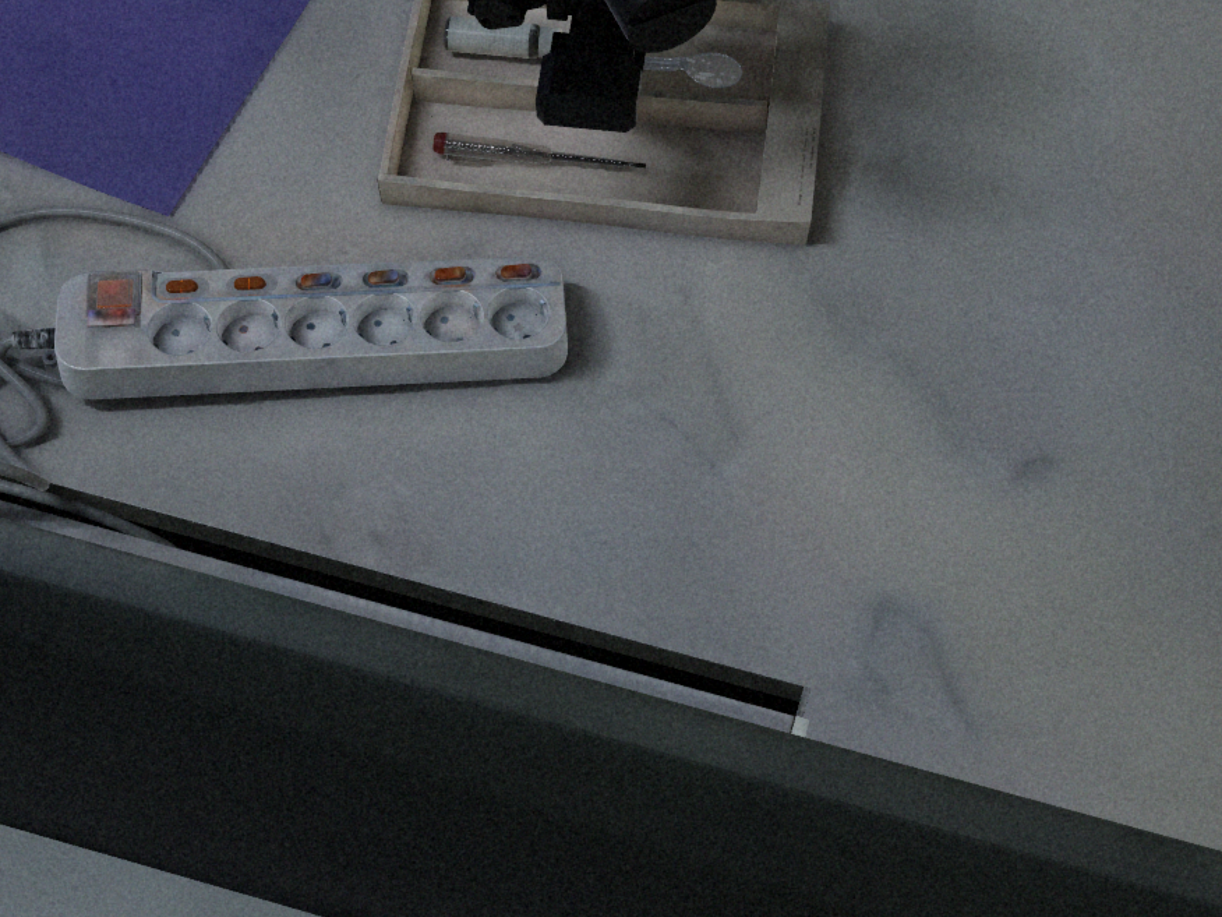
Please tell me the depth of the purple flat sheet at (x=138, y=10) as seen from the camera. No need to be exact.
1.7 meters
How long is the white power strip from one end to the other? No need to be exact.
0.3 meters
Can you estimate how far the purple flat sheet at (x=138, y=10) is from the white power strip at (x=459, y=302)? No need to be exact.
0.3 meters
